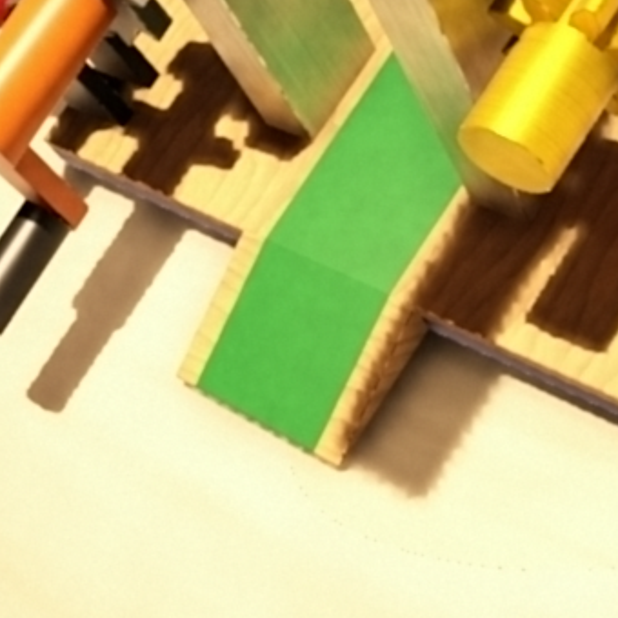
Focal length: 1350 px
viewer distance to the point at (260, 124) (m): 0.307
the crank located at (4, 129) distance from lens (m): 0.257
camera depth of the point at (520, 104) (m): 0.209
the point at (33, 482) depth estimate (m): 0.300
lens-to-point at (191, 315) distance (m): 0.305
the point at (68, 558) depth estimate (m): 0.287
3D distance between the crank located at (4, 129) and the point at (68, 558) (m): 0.094
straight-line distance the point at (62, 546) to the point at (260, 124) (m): 0.104
